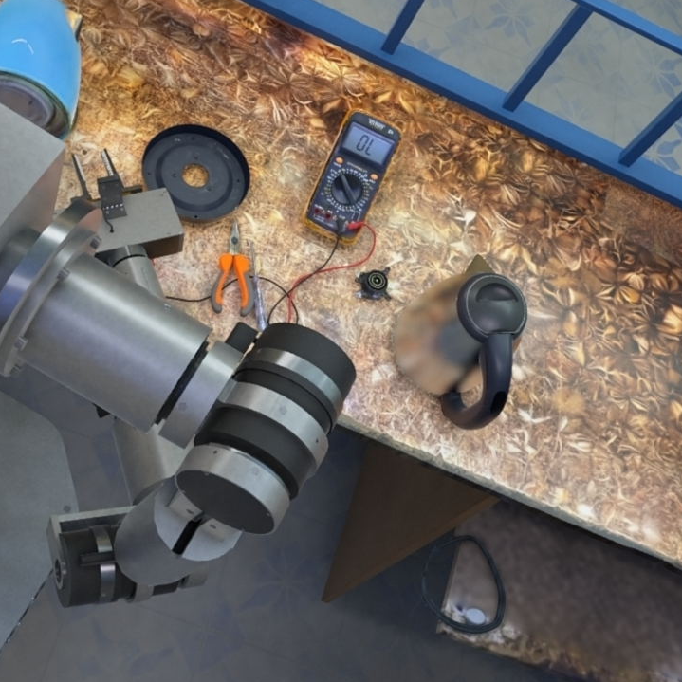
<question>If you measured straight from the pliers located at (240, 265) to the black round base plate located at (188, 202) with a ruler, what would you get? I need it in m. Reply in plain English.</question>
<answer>The distance is about 0.12 meters.</answer>
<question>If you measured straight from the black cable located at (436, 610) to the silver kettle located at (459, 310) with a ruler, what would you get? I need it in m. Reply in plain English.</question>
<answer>The distance is about 0.59 meters.</answer>
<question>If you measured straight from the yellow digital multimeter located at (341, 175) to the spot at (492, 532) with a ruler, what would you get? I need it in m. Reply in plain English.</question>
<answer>The distance is about 0.67 meters.</answer>
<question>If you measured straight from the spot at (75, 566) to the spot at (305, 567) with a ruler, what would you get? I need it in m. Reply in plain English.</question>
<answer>The distance is about 1.41 meters.</answer>
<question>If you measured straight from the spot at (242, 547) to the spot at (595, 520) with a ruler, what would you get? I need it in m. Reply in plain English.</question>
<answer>The distance is about 1.04 meters.</answer>
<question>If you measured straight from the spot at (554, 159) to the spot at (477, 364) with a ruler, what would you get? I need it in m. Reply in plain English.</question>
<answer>The distance is about 0.52 meters.</answer>
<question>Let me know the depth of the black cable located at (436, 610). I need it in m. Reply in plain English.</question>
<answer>It's about 1.82 meters away.</answer>
